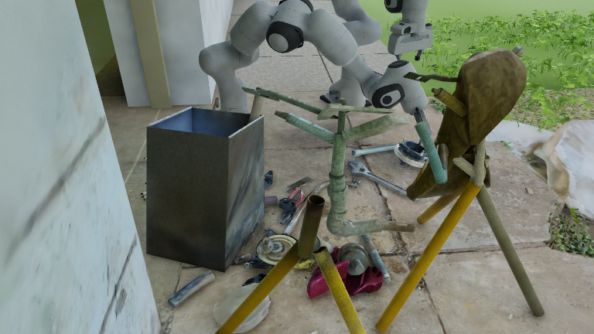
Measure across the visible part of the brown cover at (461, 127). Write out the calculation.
Actual size: about 35.9 cm
Opposite edges: (417, 198), (510, 50)
Size in pixels = sqrt((510 - 417)^2 + (198 - 50)^2) = 175 px
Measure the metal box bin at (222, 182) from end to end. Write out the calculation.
Actual size: about 44.0 cm
Opposite edges: (205, 108), (205, 268)
Size in pixels = 268 - 108 = 160 px
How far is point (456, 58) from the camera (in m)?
3.154
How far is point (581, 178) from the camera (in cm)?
158.5
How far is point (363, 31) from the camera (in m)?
1.784
